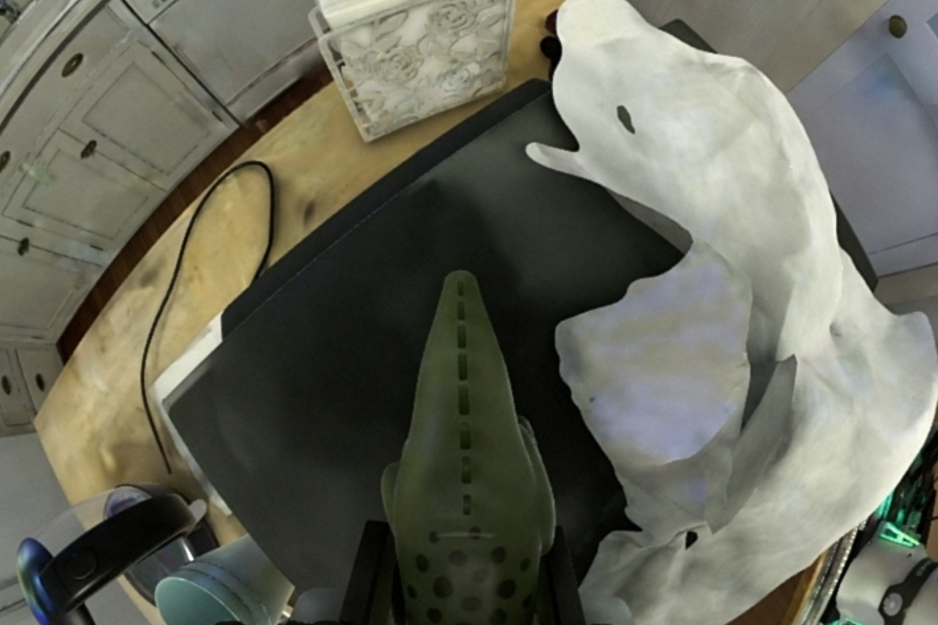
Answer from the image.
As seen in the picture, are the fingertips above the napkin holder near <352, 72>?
no

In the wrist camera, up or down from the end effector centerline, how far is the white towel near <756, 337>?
53mm up

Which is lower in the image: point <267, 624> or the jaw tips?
point <267, 624>

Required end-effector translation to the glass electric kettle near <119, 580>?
283mm to the left, 176mm down, 40mm forward

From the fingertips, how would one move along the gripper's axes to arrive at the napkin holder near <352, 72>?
90mm to the left, 208mm up, 222mm forward

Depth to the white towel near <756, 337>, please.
117mm

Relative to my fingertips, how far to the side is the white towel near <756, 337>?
104mm to the right

